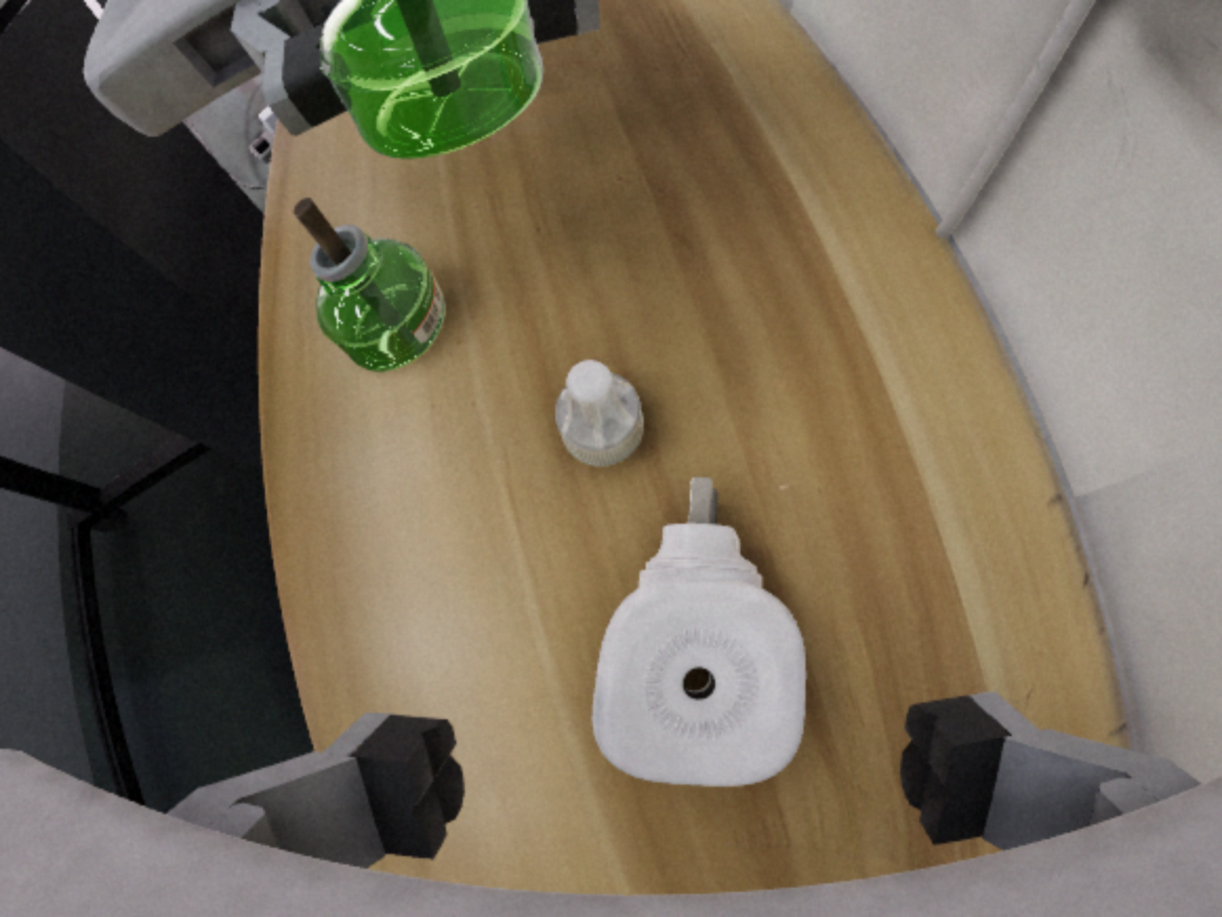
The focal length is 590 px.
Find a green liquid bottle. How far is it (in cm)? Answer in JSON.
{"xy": [476, 64], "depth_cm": 8.5}
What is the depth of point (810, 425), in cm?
20.4
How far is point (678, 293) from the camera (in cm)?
21.3
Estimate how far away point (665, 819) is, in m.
0.179
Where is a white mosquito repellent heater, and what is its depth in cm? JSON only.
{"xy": [749, 730], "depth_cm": 14.5}
